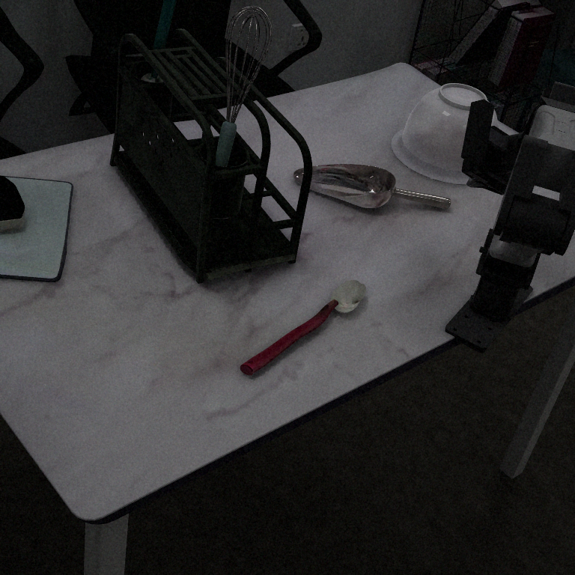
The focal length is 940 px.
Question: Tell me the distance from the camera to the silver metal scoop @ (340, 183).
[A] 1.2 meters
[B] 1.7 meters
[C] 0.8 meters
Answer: B

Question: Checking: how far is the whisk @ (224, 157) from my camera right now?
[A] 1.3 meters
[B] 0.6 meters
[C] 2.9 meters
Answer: A

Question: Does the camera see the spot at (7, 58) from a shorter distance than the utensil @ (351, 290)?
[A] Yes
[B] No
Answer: B

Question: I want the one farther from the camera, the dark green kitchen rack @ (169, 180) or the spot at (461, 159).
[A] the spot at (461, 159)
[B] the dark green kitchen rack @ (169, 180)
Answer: A

